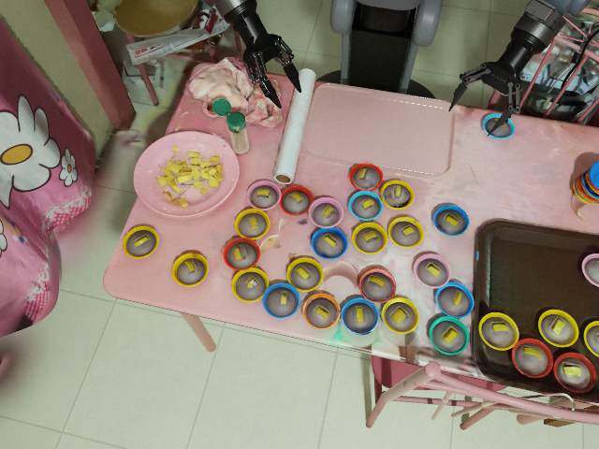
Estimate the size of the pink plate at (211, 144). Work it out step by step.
True span ~ 24.5 cm
Edges: (134, 174), (239, 174)
Span in the image = 239 - 134 = 105 px
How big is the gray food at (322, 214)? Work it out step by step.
True span ~ 6.0 cm
Edges: (312, 214), (339, 214)
Span in the image = 339 - 312 = 27 px
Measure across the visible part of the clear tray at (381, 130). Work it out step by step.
True span ~ 36.4 cm
Edges: (308, 116), (454, 141)
Span in the image = sqrt((454 - 308)**2 + (141 - 116)**2) = 148 px
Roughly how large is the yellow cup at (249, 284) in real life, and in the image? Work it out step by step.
True span ~ 7.6 cm
Edges: (232, 284), (268, 284)
Span in the image = 268 - 232 = 36 px
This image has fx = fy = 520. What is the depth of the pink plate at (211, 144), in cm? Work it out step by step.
Depth = focal length * true span / span in the image = 520 * 24.5 / 105 = 121.3 cm
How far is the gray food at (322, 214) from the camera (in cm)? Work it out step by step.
Depth = focal length * true span / span in the image = 520 * 6.0 / 27 = 115.6 cm
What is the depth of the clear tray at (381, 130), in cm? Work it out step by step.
Depth = focal length * true span / span in the image = 520 * 36.4 / 148 = 127.9 cm
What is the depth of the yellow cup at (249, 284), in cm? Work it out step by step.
Depth = focal length * true span / span in the image = 520 * 7.6 / 36 = 109.8 cm
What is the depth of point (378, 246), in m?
1.113
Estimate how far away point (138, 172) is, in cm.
120.2
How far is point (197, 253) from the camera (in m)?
1.104
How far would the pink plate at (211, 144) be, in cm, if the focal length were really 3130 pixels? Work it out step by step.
Depth = focal length * true span / span in the image = 3130 * 24.5 / 105 = 730.3 cm
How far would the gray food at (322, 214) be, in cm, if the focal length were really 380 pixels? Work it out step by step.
Depth = focal length * true span / span in the image = 380 * 6.0 / 27 = 84.4 cm
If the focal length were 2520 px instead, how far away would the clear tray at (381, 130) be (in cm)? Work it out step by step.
Depth = focal length * true span / span in the image = 2520 * 36.4 / 148 = 619.8 cm
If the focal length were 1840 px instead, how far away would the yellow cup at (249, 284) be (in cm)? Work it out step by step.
Depth = focal length * true span / span in the image = 1840 * 7.6 / 36 = 388.4 cm
